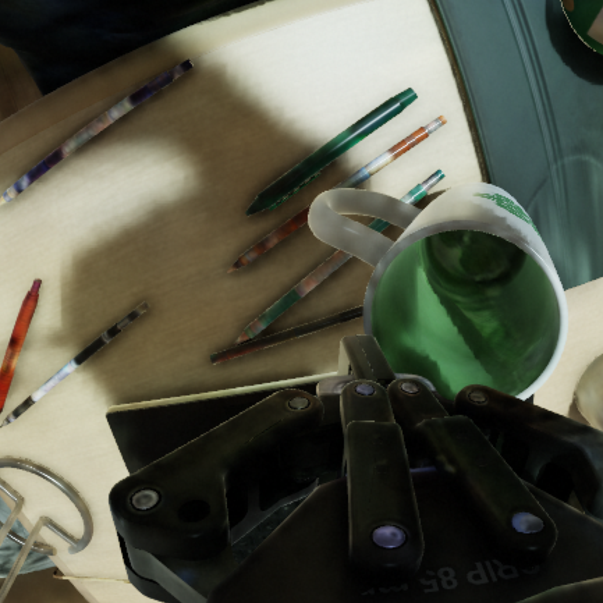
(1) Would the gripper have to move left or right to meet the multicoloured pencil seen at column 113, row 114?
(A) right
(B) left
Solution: (B)
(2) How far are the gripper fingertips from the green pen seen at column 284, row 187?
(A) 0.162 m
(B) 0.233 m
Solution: (A)
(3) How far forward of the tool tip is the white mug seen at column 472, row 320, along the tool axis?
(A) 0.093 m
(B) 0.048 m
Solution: (A)
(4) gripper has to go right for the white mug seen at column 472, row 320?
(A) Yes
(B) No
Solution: (A)
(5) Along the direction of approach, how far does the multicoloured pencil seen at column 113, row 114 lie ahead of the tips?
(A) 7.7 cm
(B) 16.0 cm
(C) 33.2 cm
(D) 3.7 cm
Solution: (B)
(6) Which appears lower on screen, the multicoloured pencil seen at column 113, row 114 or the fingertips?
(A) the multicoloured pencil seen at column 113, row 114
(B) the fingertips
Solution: (B)
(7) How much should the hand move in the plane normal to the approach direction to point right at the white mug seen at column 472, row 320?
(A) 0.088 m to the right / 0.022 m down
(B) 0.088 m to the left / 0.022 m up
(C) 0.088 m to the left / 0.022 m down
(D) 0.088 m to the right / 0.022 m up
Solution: (A)
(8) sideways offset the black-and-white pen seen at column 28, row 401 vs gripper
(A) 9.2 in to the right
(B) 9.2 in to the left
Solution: (B)
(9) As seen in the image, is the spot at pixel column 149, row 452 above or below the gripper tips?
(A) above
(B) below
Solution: (B)
